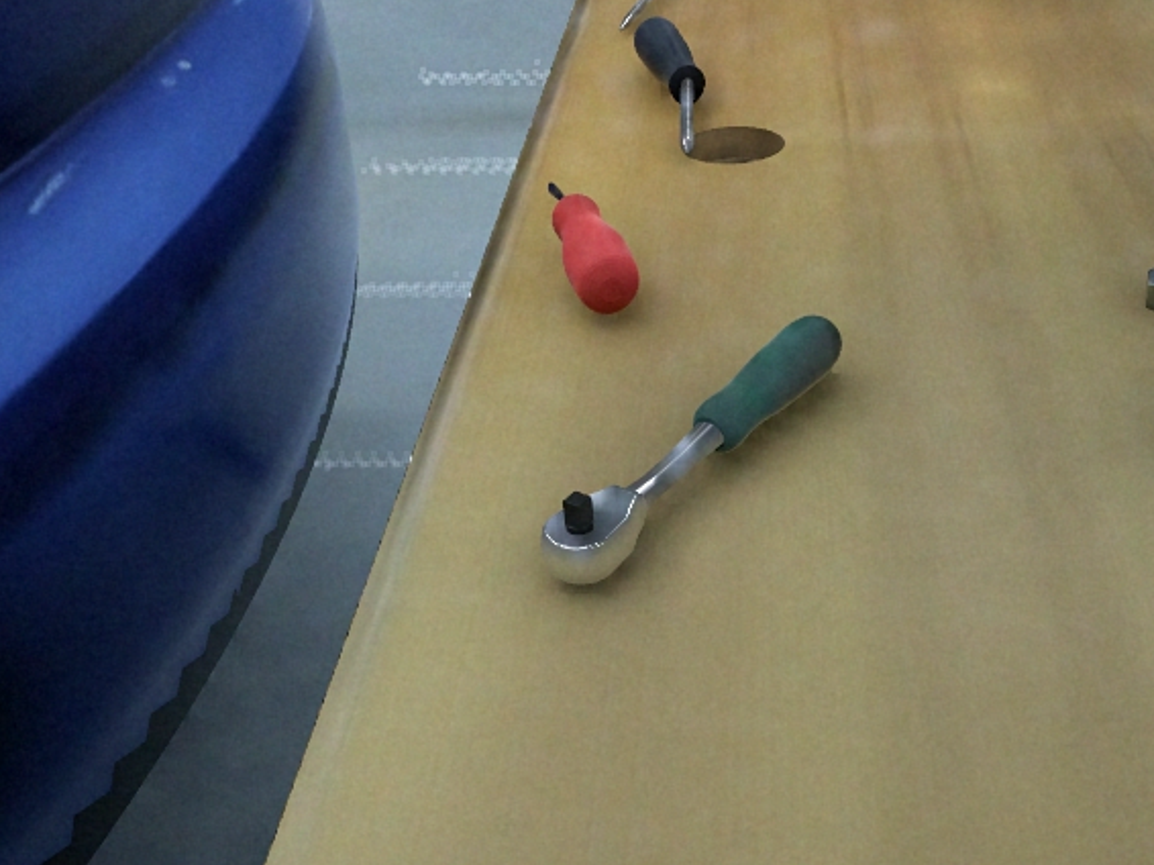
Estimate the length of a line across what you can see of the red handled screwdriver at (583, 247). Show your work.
Real size ≈ 2.5 cm
Endpoints: (562, 257), (619, 232)
Size in the image = √((619 - 562)² + (257 - 232)²) = 62 px
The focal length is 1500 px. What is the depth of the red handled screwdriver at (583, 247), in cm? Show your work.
Distance = focal length × real size / size in the image = 1500 × 2.5 / 62 = 60.5 cm
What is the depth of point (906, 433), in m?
0.518
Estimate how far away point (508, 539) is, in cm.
48.1
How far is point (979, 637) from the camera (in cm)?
42.6
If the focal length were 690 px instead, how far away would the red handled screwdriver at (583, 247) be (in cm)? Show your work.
Distance = focal length × real size / size in the image = 690 × 2.5 / 62 = 27.8 cm
